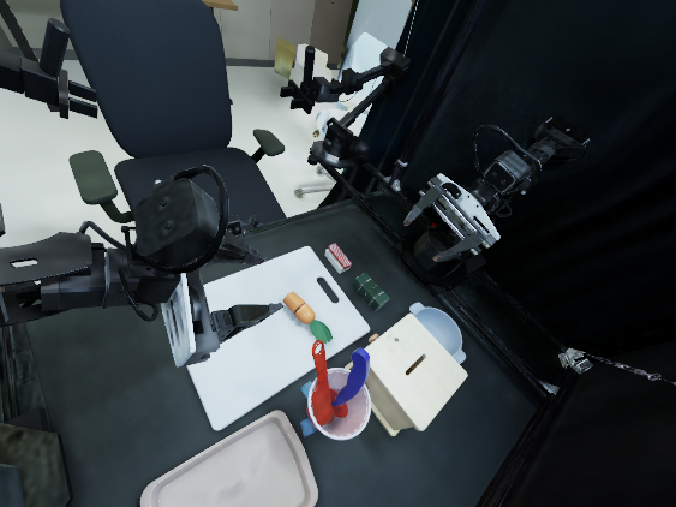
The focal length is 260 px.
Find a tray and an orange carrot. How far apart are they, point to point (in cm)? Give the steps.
Tray: at (250, 478), depth ≈ 40.0 cm
Orange carrot: at (316, 324), depth ≈ 54.1 cm
Difference in the image plane ≈ 23.1 cm
Depth difference = 54.1 - 40.0 = 14.1 cm
Straight-line distance = √(difference in the image plane² + depth difference²) = √(23.1² + 14.1²) = 27.1 cm
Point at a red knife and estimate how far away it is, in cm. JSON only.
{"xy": [321, 417], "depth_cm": 43.3}
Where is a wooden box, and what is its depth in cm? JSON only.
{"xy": [406, 391], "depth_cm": 42.8}
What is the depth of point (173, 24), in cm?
81.3
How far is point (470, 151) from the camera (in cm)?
71.8
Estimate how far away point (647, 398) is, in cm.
44.1
